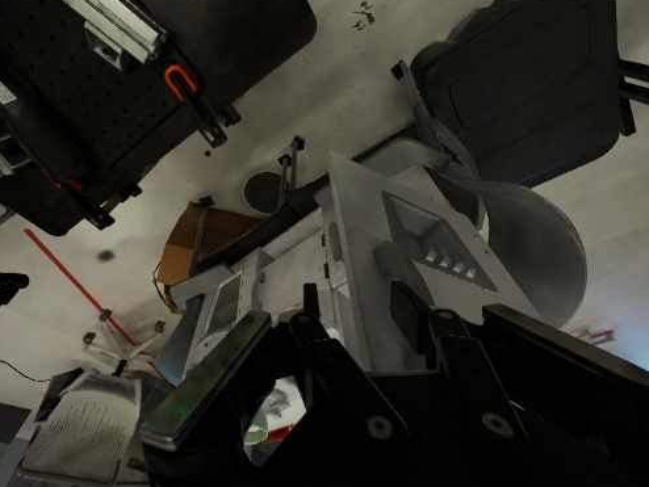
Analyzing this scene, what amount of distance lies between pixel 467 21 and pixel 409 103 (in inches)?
11.04

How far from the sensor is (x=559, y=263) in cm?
65.7

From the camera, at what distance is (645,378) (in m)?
0.09

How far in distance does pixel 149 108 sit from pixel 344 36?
2.783ft

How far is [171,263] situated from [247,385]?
1.18 m

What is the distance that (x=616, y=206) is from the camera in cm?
156.8

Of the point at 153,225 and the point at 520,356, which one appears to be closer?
the point at 520,356

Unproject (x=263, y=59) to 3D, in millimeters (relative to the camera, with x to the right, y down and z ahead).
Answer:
(-80, -233, 356)

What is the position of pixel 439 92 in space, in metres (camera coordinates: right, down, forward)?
(0.308, -0.420, 0.841)

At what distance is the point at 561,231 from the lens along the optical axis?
1.881 ft

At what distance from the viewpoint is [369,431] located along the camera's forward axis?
0.219 ft

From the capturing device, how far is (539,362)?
10.9cm

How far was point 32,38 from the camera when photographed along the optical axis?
11.91 inches

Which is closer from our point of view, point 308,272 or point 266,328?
point 266,328

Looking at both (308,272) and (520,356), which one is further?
(308,272)

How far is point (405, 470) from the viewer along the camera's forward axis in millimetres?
66

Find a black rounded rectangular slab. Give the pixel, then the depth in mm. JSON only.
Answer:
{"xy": [555, 76], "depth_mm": 852}

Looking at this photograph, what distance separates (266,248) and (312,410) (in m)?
0.82
